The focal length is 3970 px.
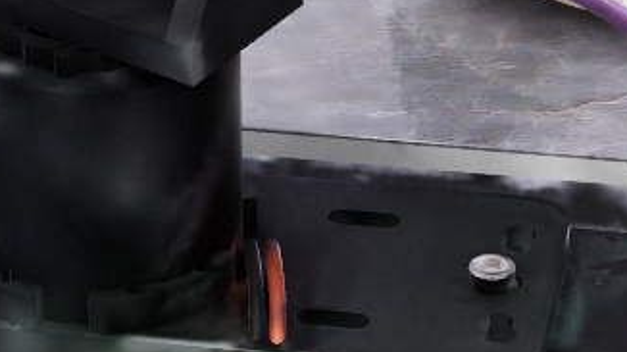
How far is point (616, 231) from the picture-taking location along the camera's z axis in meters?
0.893

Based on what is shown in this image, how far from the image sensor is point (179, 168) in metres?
0.823

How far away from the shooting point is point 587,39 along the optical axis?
0.967 metres

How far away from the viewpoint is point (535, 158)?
3.040 feet

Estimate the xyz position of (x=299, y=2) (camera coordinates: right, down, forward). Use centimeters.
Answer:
(-0.3, -3.6, 82.1)

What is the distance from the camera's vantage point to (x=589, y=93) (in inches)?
37.26

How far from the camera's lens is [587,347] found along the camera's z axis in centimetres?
85.6

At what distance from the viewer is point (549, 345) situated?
0.857 m

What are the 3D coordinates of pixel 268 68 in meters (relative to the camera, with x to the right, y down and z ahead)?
(-0.011, -0.026, 0.957)

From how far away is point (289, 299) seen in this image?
84.5cm

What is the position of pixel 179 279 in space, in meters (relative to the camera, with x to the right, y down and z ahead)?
(-0.028, 0.022, 0.836)

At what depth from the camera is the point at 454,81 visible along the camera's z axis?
95.1cm
